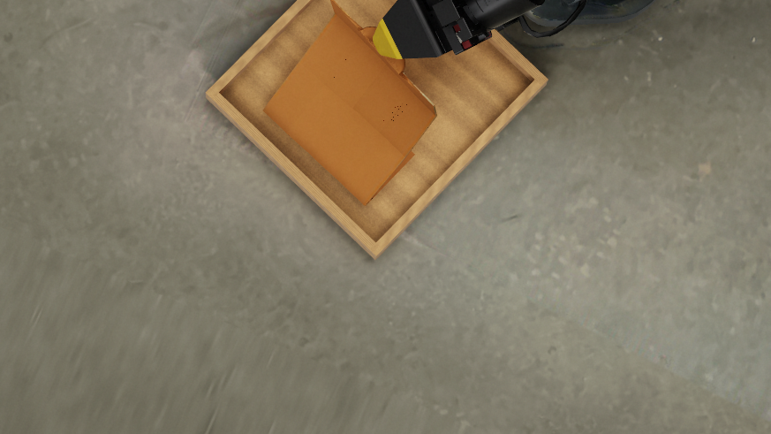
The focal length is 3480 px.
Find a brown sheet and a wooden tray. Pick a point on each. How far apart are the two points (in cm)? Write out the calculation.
Brown sheet: pixel (331, 86), depth ≈ 291.2 cm
Wooden tray: pixel (404, 224), depth ≈ 291.8 cm
Gap across the image ≈ 13.1 cm
Depth gap = 291.8 − 291.2 = 0.6 cm
Distance = √(gap across the image² + depth gap²) = √(13.1² + 0.6²) = 13.1 cm
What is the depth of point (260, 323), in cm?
292.6
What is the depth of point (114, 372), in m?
2.917
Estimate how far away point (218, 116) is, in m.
2.959
